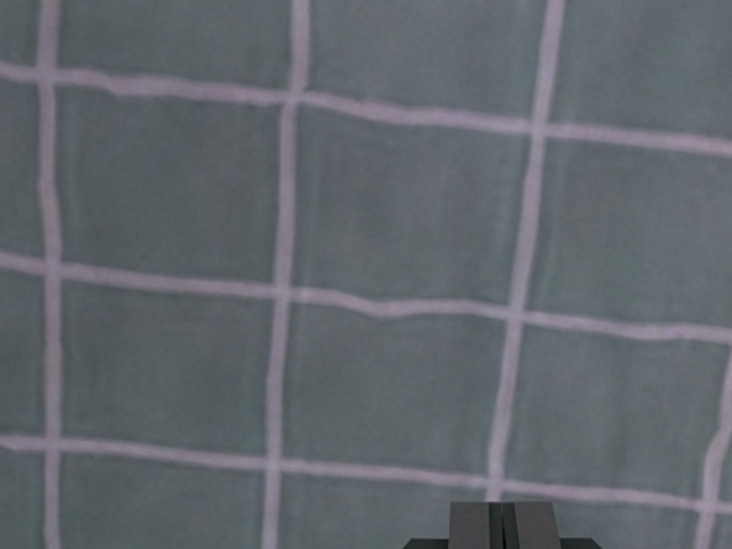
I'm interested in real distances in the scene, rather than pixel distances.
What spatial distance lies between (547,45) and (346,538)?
0.114 meters

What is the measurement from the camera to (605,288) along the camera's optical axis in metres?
0.227

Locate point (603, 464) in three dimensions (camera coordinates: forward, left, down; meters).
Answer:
(0.238, -0.051, 0.041)

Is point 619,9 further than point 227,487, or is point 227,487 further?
point 227,487

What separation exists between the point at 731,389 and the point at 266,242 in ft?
0.333

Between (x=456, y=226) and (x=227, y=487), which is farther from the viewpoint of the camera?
(x=227, y=487)

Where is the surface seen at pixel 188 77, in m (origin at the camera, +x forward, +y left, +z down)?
(0.223, 0.034, -0.038)

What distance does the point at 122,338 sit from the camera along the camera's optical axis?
0.239 metres

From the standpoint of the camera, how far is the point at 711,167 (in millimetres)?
219

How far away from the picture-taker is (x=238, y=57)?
22.1 centimetres

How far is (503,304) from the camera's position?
230mm

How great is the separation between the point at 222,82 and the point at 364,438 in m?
0.079

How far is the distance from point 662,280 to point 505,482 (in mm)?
55

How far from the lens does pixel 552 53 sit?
0.706ft

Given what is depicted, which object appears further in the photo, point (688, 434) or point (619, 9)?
point (688, 434)

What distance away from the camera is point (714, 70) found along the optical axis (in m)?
0.214

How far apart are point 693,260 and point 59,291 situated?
0.426 ft

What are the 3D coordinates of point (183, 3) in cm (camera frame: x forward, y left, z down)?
(21.9, 3.4, -5.1)

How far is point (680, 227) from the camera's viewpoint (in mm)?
223

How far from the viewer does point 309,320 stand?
0.235 metres
